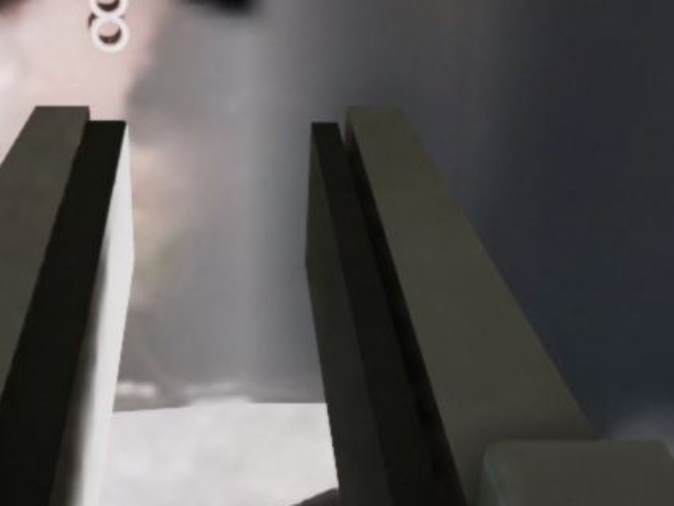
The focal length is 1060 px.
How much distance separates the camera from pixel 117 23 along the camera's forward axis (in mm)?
106

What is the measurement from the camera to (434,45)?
109 millimetres

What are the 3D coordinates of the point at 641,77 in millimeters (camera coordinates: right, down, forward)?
(27, -16, 100)

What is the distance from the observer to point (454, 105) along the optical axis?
0.368 ft

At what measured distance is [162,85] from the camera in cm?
11.2

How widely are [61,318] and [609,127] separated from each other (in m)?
0.066

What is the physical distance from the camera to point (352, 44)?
110 millimetres

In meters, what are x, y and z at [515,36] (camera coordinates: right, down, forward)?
(0.017, -0.021, 0.105)

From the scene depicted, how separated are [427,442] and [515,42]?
64 millimetres

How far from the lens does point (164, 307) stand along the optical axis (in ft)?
0.411

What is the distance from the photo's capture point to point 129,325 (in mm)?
126

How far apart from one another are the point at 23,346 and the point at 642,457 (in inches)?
1.14

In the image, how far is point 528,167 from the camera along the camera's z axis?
110 millimetres

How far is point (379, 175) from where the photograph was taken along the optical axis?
7.0 centimetres

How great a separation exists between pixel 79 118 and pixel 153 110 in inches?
1.44

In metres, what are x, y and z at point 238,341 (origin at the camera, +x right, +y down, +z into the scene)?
(-0.012, 0.011, 0.129)
